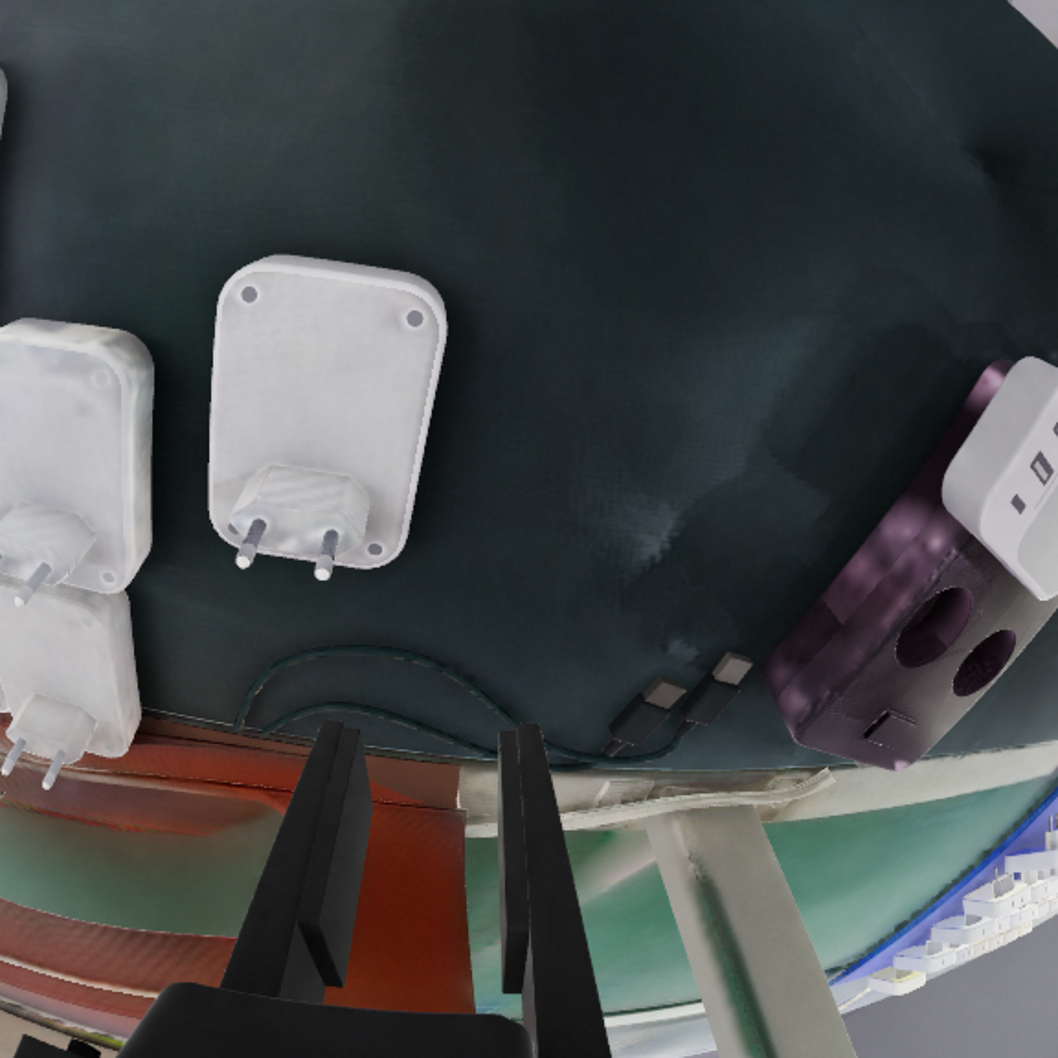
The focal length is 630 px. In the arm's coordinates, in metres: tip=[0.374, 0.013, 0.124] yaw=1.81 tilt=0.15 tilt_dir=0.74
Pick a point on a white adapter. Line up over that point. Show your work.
White adapter: at (1049, 456)
Going straight down, the gripper lands at: (429, 505)
Gap right in the picture ≈ 0.180 m
Gap up in the picture ≈ 0.048 m
Picture right, in the arm's axes = (cos(yaw), sin(yaw)) = (cos(1.81), sin(1.81)) = (-0.237, 0.972)
Picture up, in the arm's axes = (-sin(yaw), cos(yaw)) = (-0.972, -0.237)
Move = gap right * picture right + gap up * picture up = 0.180 * (-0.237, 0.972) + 0.048 * (-0.972, -0.237) = (-0.089, 0.164) m
New position = tip + move = (0.374, 0.013) + (-0.089, 0.164) = (0.285, 0.177) m
Length of the move = sqrt((-0.089)^2 + 0.164^2) = 0.187 m
Lined up to begin with (within 0.02 m)? 0.187 >= 0.02, so no
